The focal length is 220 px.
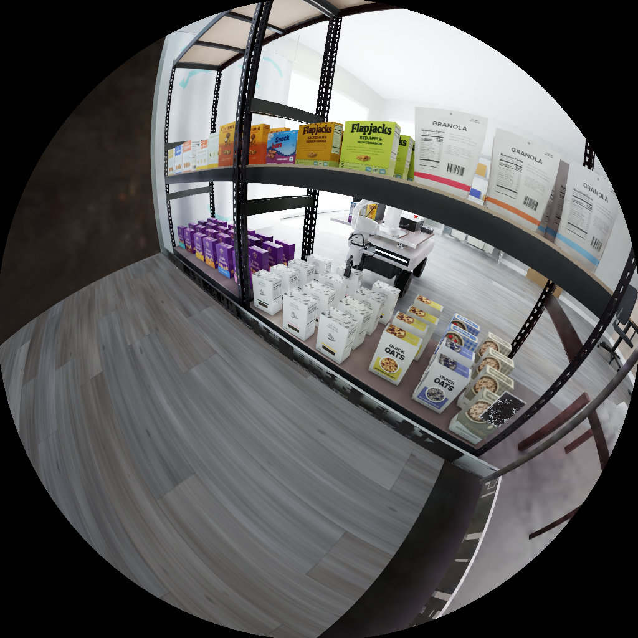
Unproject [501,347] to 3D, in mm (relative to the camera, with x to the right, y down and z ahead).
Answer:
(755, 120, 697)

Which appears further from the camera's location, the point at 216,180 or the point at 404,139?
the point at 216,180

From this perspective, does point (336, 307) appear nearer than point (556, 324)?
No

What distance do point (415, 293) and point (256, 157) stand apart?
136.0 cm

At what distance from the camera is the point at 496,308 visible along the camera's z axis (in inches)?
61.92

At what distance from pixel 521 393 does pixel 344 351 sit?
109.0cm

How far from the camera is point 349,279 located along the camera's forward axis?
3.510ft

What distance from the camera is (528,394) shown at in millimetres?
818

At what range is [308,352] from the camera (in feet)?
2.939

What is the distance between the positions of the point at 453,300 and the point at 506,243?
1.404 metres

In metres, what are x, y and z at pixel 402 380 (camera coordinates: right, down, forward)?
(0.316, 0.233, 0.782)

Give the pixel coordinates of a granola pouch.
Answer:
(511,169)

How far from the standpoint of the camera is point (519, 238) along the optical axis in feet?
0.947

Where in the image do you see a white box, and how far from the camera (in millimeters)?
(332, 342), 791 millimeters

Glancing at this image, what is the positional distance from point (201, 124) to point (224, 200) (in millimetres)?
855

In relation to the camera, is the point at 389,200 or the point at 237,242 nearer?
the point at 389,200

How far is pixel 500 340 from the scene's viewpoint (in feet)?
2.330

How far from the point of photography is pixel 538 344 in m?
1.213

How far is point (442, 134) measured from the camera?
0.328 metres
